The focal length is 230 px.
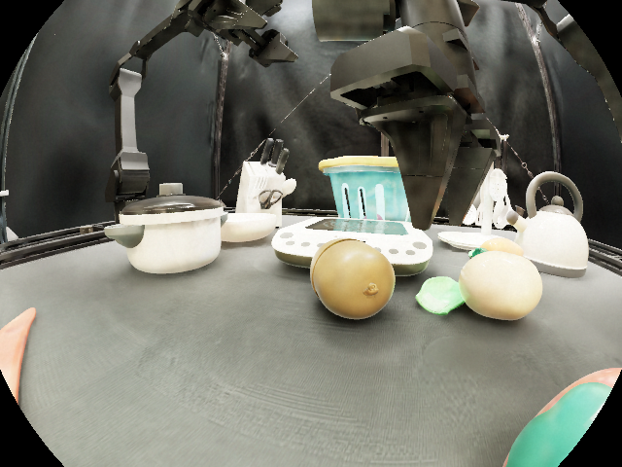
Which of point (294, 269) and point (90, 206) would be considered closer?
point (294, 269)

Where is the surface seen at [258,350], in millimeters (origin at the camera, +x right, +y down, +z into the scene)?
(-25, 56, 100)

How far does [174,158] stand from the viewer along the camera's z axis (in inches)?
24.56

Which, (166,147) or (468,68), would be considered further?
(166,147)

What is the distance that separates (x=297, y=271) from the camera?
21.5cm

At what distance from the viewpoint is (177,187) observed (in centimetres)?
20.8

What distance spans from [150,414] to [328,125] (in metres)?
0.73

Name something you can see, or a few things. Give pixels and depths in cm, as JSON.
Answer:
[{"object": "white pot", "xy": [191, 246], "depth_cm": 19.0}, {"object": "dark pot lid", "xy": [167, 202], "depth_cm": 17.4}, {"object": "toy egg", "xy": [485, 291], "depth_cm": 10.5}, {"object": "brown kiwi", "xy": [348, 287], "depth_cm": 11.1}, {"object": "white bowl", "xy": [257, 227], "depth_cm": 30.5}]

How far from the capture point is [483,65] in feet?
1.49

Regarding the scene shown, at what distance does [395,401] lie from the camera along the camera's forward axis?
0.07m

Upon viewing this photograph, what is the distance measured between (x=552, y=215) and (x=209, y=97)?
1.00m

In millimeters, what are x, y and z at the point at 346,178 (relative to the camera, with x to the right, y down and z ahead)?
(58, -89, 371)

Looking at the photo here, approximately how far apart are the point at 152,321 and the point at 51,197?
0.53 metres

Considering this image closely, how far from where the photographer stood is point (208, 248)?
207 millimetres

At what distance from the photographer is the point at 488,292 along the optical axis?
104 mm

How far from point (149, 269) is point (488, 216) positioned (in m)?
0.52

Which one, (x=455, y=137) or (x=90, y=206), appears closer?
(x=455, y=137)

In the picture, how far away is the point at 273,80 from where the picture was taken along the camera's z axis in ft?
2.25
